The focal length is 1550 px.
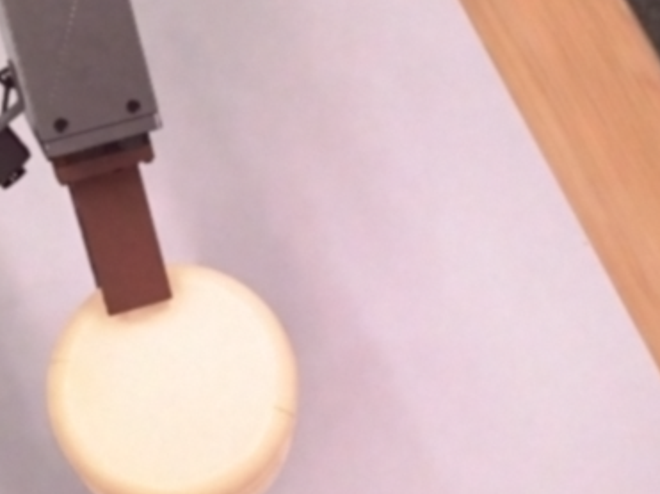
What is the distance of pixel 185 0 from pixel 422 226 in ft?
0.60

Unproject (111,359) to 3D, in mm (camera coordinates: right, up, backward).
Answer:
(-88, -46, -626)

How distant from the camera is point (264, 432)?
621mm

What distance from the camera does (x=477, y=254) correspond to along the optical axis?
0.83 meters

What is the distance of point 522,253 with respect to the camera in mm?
835

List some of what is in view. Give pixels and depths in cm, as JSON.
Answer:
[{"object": "cream ring shaped container", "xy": [166, 423], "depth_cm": 62.0}]

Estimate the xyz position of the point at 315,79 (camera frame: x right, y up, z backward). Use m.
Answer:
(-0.008, 0.092, -0.859)

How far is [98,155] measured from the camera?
0.59 m

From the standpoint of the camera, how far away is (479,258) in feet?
2.73

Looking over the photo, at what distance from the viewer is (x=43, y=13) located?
54.6 cm

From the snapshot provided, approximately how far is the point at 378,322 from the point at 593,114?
0.18 meters

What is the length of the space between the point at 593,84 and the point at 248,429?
1.206 ft

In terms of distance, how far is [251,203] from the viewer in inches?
32.74

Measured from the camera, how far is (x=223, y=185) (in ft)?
2.73
